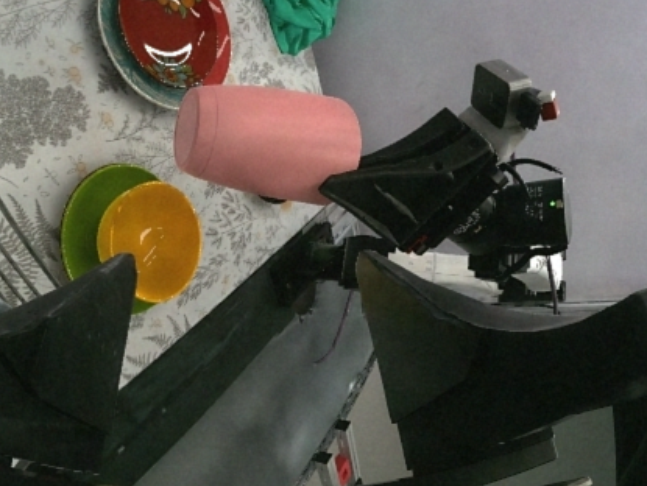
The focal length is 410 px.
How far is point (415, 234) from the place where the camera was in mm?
294

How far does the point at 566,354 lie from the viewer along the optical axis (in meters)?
0.053

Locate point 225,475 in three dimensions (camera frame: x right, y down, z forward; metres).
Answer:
(-0.136, 0.364, 0.546)

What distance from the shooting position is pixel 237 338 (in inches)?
22.21

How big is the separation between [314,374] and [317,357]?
0.116ft

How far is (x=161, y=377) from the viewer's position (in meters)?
0.437

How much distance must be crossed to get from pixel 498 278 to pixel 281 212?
374 millimetres

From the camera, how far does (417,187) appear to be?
287 mm

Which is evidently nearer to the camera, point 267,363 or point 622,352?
point 622,352

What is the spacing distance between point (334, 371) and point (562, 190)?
68.3 cm

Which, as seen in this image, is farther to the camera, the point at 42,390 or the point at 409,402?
the point at 409,402

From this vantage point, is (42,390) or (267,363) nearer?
(42,390)

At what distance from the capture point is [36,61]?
27.5 centimetres

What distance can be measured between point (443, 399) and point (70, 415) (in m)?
0.091

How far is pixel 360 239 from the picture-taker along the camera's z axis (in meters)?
0.625

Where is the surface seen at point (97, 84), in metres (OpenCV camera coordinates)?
(-0.225, -0.157, 0.340)

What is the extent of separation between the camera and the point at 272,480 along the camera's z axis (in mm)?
663
